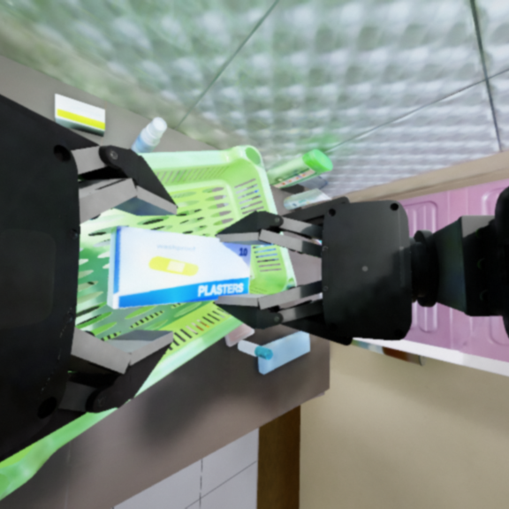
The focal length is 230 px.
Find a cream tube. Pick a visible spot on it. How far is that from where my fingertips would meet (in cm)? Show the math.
Where the fingertips would meet: pixel (163, 272), depth: about 15.6 cm
Cream tube: pixel (299, 201), depth: about 56.9 cm
Ahead = object depth - fingertip depth = 56.9 - 15.6 = 41.3 cm
Right of the fingertips: about 13.5 cm
Down from the fingertips: about -14.5 cm
Distance = sqrt(ahead^2 + right^2 + down^2) = sqrt(41.3^2 + 13.5^2 + (-14.5)^2) = 45.8 cm
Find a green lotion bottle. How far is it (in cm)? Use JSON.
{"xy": [295, 171], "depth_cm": 50.3}
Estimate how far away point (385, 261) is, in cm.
12.7
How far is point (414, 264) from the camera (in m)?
0.128
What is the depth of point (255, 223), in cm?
17.2
